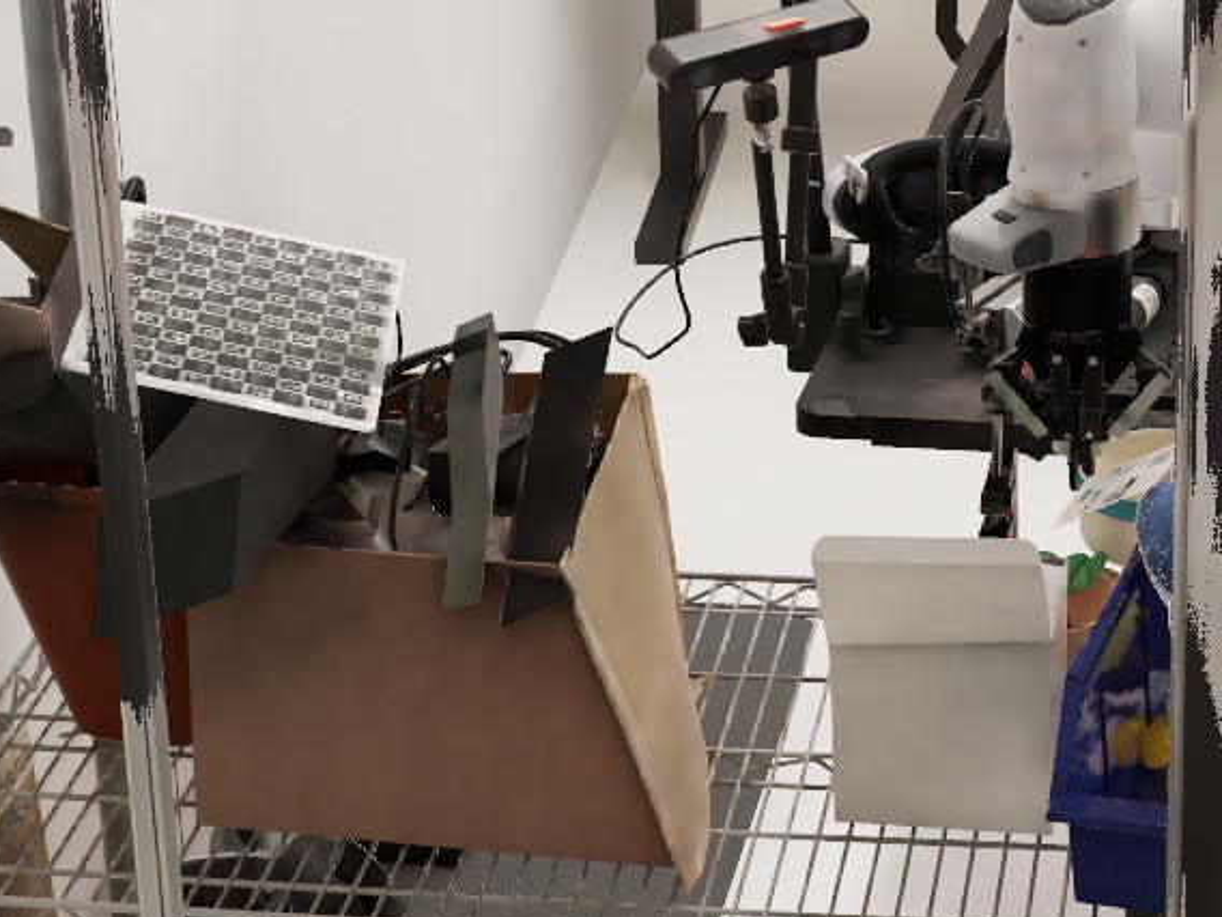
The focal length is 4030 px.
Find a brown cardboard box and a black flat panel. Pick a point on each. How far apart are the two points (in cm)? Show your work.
Brown cardboard box: pixel (371, 661), depth ≈ 252.5 cm
Black flat panel: pixel (547, 457), depth ≈ 253.6 cm
Offset in the image plane ≈ 16.9 cm
Depth offset = 253.6 − 252.5 = 1.1 cm
Straight-line distance = √(offset in the image plane² + depth offset²) = √(16.9² + 1.1²) = 16.9 cm
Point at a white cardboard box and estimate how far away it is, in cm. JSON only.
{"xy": [947, 612], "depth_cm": 246.5}
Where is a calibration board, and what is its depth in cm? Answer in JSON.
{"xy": [192, 330], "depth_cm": 257.4}
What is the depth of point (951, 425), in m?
3.099
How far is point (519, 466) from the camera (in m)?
2.644
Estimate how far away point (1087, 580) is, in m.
2.753
